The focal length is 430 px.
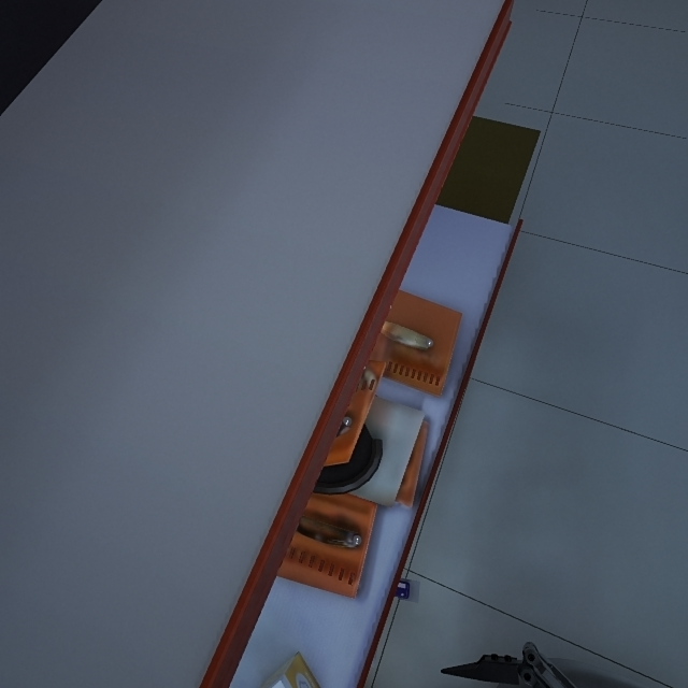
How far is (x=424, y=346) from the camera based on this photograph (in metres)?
0.633

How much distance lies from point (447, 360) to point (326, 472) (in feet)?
0.778

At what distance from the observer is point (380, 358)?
0.645 meters

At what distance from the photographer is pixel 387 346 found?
65.1 centimetres

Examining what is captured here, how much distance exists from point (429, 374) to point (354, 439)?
15.7 cm

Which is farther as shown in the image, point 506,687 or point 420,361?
point 506,687

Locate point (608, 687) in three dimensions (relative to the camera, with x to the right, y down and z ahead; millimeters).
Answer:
(556, 721, 910)

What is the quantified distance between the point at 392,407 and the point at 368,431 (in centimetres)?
5.3

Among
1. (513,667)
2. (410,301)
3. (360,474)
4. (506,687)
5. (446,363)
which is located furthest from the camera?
(506,687)

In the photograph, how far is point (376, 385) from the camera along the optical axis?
57.3 cm

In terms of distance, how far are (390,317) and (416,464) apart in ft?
0.724

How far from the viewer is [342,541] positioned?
0.546 metres

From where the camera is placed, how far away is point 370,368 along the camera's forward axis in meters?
0.574

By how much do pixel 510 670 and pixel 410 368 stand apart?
0.373 metres

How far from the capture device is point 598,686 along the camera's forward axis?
0.910 m

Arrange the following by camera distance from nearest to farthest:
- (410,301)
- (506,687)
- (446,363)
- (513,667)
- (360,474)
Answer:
1. (513,667)
2. (360,474)
3. (446,363)
4. (410,301)
5. (506,687)

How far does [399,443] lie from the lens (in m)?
0.592

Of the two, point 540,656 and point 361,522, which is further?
point 361,522

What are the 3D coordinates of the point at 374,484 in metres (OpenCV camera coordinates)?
(0.041, 0.186, 0.574)

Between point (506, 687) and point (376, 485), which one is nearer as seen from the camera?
point (376, 485)

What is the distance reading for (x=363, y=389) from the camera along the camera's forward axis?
559mm

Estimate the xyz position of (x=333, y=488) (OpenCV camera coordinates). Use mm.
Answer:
(-13, 184, 553)

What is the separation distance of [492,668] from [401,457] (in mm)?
272
